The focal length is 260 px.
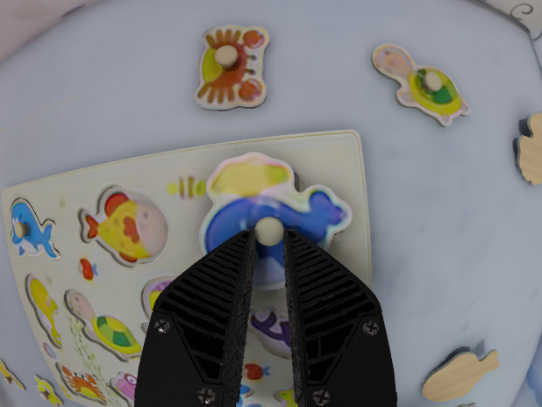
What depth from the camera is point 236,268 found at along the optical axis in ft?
0.28

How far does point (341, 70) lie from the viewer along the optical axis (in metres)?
0.14

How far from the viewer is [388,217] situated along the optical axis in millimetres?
144

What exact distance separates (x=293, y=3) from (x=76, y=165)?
0.614ft

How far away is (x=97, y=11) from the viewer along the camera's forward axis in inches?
5.33

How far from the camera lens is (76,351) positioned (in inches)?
5.95

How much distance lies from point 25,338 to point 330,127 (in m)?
0.36

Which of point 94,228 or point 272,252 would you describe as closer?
point 272,252

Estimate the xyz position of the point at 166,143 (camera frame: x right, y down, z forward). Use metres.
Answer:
(-0.063, -0.036, 0.143)

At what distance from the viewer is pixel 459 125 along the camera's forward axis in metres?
0.14

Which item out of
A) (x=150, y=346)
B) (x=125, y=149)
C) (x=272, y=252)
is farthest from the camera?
(x=125, y=149)

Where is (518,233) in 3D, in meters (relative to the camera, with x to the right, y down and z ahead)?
(0.206, 0.029, 0.143)

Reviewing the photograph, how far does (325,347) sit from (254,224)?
0.07 meters

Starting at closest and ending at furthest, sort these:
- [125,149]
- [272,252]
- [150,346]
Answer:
1. [150,346]
2. [272,252]
3. [125,149]

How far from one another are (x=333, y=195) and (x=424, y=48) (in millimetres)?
131

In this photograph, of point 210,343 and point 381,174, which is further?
point 381,174

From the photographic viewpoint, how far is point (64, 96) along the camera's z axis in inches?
5.57

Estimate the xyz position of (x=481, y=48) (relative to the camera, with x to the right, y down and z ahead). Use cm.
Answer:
(17.3, -12.5, 13.2)

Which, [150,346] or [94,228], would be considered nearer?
[150,346]

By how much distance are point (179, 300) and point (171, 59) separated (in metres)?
0.14

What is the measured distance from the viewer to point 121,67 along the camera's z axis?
0.14 metres

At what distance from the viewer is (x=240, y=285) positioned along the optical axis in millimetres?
79

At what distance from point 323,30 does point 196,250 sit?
0.514 ft
